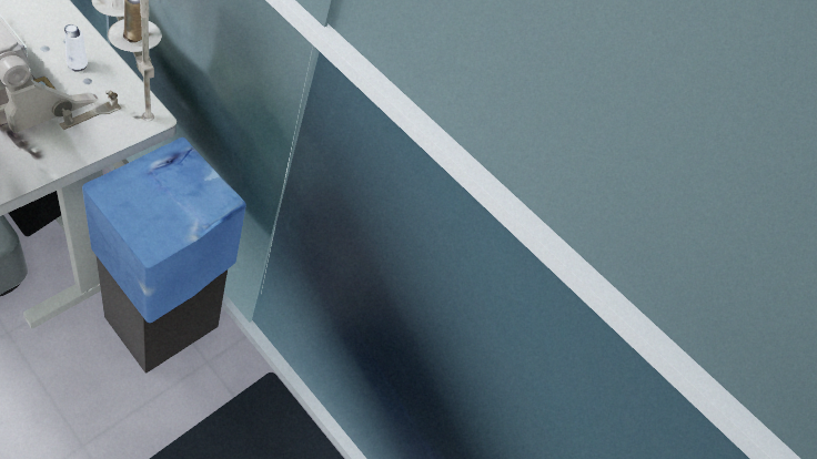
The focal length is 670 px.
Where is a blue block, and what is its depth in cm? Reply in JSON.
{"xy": [151, 220], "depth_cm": 163.0}
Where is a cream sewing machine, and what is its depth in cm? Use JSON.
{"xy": [30, 100], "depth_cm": 159.7}
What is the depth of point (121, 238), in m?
1.59
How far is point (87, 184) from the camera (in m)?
1.65
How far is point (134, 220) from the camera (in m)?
1.62
